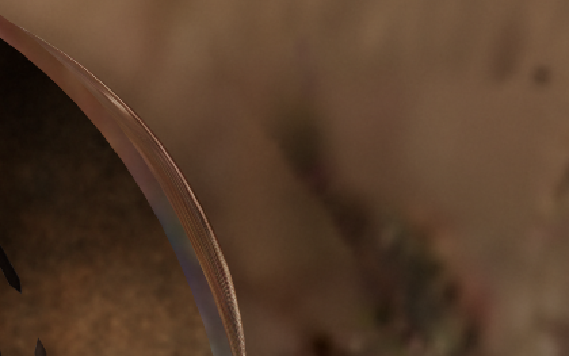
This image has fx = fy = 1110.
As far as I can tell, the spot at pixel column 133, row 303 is 5.8in from the camera.
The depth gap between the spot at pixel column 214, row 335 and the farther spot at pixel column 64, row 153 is 1.5in.
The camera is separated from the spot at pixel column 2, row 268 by 5.7in.
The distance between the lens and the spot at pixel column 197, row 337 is 5.8in.
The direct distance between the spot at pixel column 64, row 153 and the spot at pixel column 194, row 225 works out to 1.1in.
